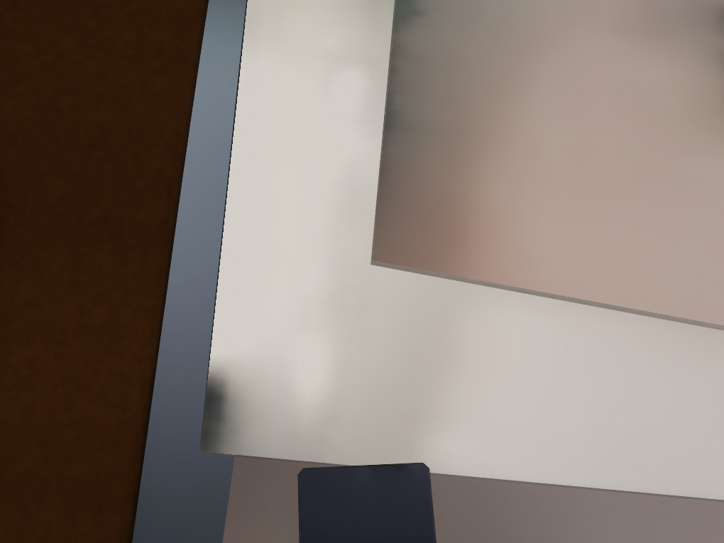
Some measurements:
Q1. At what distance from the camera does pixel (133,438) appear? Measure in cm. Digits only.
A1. 15.6

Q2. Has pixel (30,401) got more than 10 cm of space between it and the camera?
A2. Yes.

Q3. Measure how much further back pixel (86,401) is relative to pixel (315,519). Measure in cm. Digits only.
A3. 5.2

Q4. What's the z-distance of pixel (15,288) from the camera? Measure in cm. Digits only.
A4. 16.6

